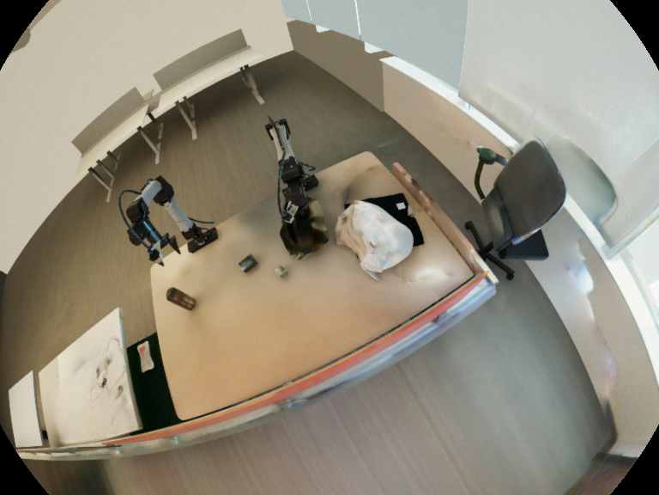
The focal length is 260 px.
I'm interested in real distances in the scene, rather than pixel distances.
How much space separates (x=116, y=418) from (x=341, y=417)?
4.656ft

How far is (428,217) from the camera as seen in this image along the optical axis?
1.17 metres

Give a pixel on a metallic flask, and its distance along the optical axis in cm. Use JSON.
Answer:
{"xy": [176, 293], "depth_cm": 101.8}

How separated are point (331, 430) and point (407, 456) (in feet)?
1.76

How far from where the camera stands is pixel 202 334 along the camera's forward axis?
107.3cm

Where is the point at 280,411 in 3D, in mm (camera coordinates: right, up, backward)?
(-187, -620, -830)

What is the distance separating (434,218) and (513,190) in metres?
0.50

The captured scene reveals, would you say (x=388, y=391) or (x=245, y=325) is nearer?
(x=245, y=325)

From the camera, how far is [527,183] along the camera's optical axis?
38.53 inches

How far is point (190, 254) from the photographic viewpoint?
51.32 inches

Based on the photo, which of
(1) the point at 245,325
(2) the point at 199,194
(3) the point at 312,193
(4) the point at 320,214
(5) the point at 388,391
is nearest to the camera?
(1) the point at 245,325

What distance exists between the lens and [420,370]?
58.68 inches

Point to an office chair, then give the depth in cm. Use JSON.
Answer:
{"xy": [543, 193], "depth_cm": 86.8}

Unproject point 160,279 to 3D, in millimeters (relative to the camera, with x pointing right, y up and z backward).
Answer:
(-975, -186, -1263)

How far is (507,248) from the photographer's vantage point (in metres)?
1.22

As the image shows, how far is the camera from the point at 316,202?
1.22 metres

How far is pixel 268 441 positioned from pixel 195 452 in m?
0.68

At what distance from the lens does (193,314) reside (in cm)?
112.9

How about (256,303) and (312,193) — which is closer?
(256,303)
